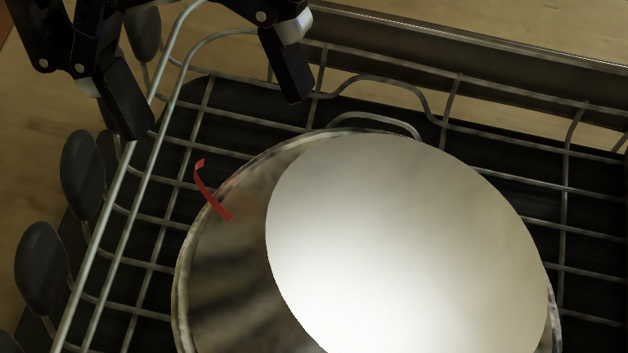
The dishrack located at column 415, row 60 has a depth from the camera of 62.6 cm.
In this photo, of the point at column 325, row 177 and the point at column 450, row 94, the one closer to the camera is the point at column 325, row 177.
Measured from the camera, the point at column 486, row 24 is 76.4 cm away.
